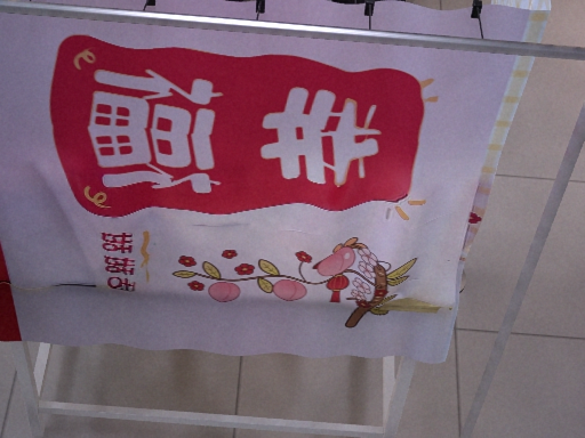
Can you tell if the point at column 487, row 413 is more than 400 cm away from the camera?
A: Yes B: No
B
Depth reading at the point at column 78, row 399?
A: 308 cm B: 162 cm
A
Along the viewing direction, how far away is the point at column 534, row 219?
A: 357 cm B: 767 cm C: 1648 cm D: 166 cm
A
what depth is the point at column 349, row 428 at
A: 844 cm B: 291 cm C: 592 cm D: 415 cm
B
